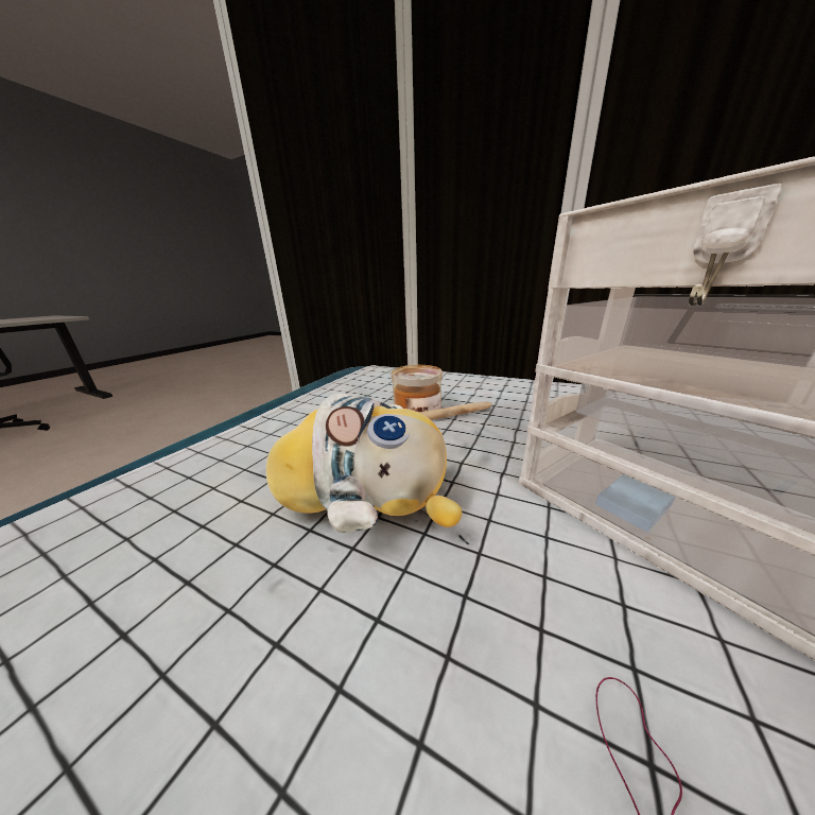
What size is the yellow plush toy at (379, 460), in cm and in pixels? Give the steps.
Physical size ≈ 15.5 cm
Edges: (266, 467), (446, 457)
Size in pixels = √((446 - 266)² + (467 - 457)²) = 180 px
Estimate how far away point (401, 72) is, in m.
0.922
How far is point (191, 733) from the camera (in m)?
0.142
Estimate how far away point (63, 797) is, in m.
0.125
